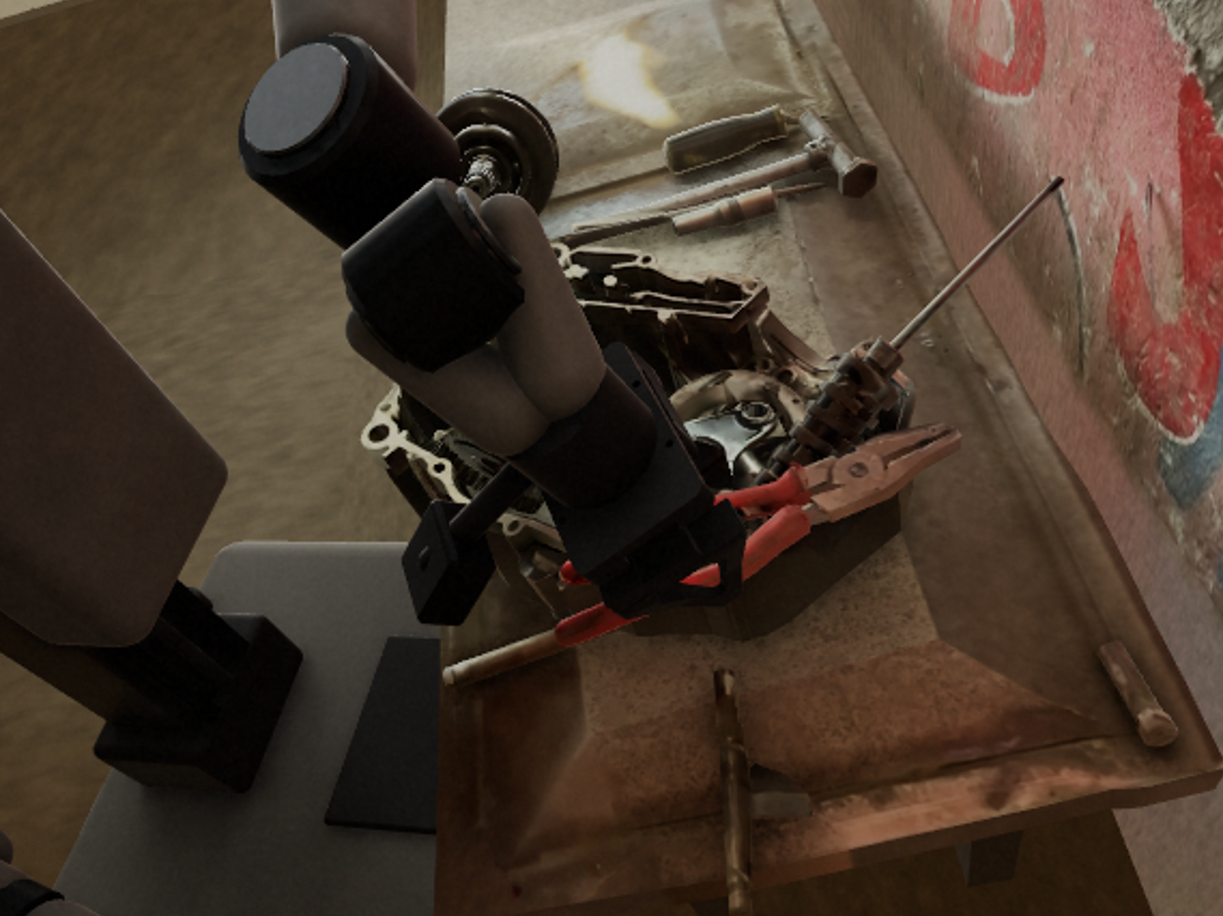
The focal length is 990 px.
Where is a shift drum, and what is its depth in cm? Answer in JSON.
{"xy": [858, 392], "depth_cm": 52.7}
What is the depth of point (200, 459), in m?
0.739
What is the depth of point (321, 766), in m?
0.968
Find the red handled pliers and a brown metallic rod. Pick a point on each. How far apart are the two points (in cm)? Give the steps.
Red handled pliers: pixel (794, 491), depth ≈ 51.5 cm
Brown metallic rod: pixel (757, 790), depth ≈ 51.9 cm
Difference in the image plane ≈ 15.8 cm
Depth difference = 51.9 − 51.5 = 0.4 cm
Distance = √(difference in the image plane² + depth difference²) = √(15.8² + 0.4²) = 15.8 cm
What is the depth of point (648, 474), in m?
0.414
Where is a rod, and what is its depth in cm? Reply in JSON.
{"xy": [512, 661], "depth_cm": 62.2}
